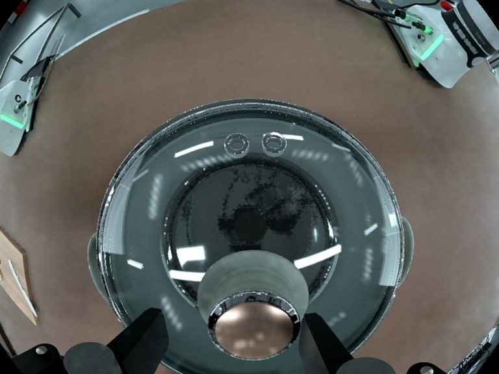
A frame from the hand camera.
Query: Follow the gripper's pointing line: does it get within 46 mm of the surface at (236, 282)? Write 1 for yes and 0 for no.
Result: 1
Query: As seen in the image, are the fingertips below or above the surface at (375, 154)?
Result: below
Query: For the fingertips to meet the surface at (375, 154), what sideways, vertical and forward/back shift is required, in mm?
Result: right: 204; up: 121; forward: 188
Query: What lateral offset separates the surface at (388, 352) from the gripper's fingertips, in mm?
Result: right: 303
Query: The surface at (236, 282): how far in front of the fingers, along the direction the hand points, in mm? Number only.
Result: 9
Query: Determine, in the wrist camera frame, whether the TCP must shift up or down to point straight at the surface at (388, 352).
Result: down
